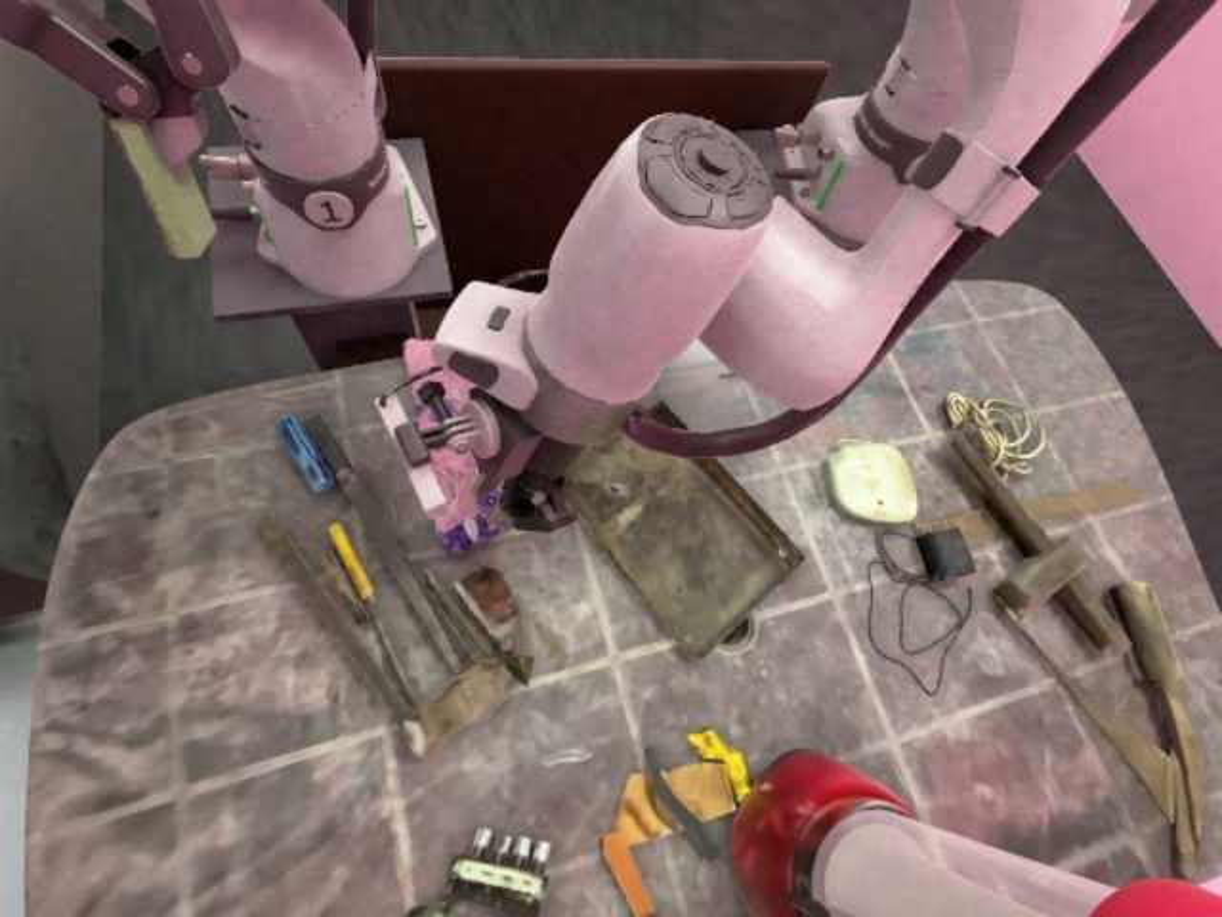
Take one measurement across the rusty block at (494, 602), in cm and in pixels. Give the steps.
Real size ≈ 7.6 cm
Edge pixels: (471, 572), (522, 640)
Size in pixels = √((522 − 471)² + (640 − 572)²) = 85 px
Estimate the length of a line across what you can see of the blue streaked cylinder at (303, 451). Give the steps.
Real size ≈ 8.0 cm
Edge pixels: (283, 418), (326, 489)
Size in pixels = √((326 − 283)² + (489 − 418)²) = 83 px
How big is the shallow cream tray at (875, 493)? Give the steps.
Real size ≈ 9.3 cm
Edge pixels: (831, 481), (912, 481)
Size in pixels = 912 − 831 = 81 px
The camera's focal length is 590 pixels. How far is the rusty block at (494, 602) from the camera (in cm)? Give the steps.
Distance from the camera = focal length × real size ÷ size in pixels = 590 × 7.6 ÷ 85 = 52.8 cm
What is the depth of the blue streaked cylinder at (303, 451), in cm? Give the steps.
Distance from the camera = focal length × real size ÷ size in pixels = 590 × 8.0 ÷ 83 = 56.9 cm
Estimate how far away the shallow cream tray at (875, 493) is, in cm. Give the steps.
Distance from the camera = focal length × real size ÷ size in pixels = 590 × 9.3 ÷ 81 = 67.7 cm
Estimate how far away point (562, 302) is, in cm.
30.0
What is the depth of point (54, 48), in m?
0.15
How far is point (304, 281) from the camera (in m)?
0.63
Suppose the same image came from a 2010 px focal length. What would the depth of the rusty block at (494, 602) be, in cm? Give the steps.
Distance from the camera = focal length × real size ÷ size in pixels = 2010 × 7.6 ÷ 85 = 179.7 cm
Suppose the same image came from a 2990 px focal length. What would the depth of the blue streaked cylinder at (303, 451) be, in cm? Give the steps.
Distance from the camera = focal length × real size ÷ size in pixels = 2990 × 8.0 ÷ 83 = 288.2 cm
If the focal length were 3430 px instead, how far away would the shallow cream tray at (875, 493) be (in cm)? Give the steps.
Distance from the camera = focal length × real size ÷ size in pixels = 3430 × 9.3 ÷ 81 = 393.8 cm
